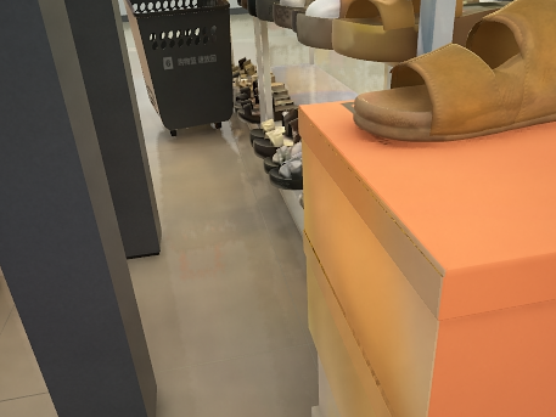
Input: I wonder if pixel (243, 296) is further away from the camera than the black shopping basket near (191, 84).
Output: no
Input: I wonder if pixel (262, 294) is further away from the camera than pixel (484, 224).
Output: yes
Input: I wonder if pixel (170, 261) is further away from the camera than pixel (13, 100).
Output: yes
